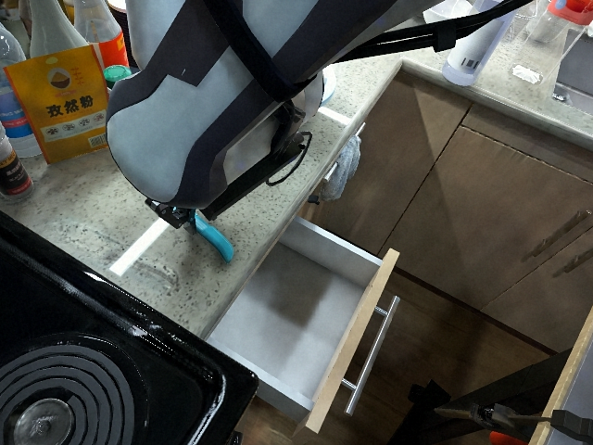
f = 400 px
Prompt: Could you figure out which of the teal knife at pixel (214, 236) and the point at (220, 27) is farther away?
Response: the teal knife at pixel (214, 236)

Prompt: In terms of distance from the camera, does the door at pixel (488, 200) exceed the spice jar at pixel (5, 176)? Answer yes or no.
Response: yes

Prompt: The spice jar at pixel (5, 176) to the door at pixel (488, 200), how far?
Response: approx. 109.8 cm

